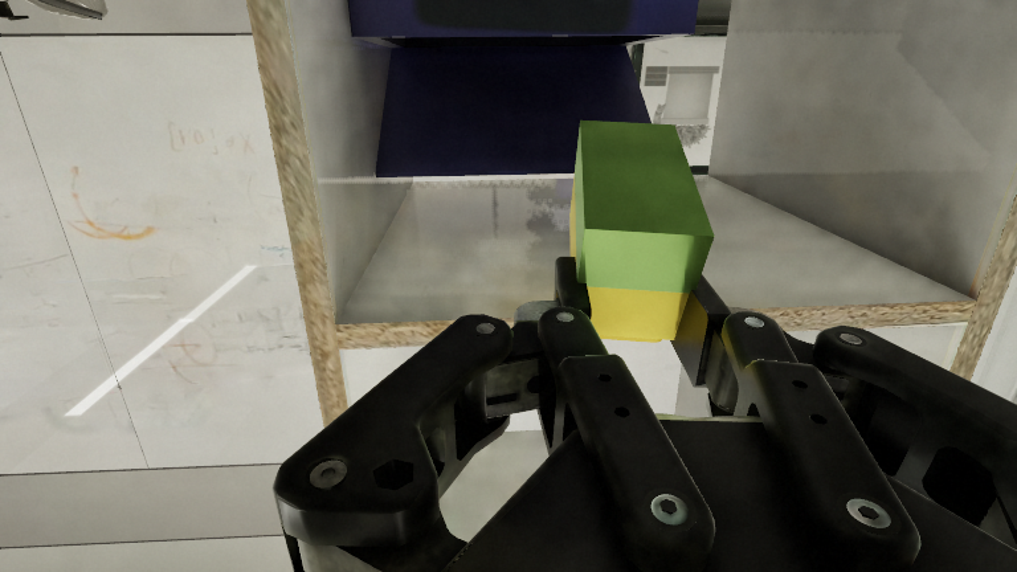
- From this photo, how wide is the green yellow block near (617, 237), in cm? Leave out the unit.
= 3.5
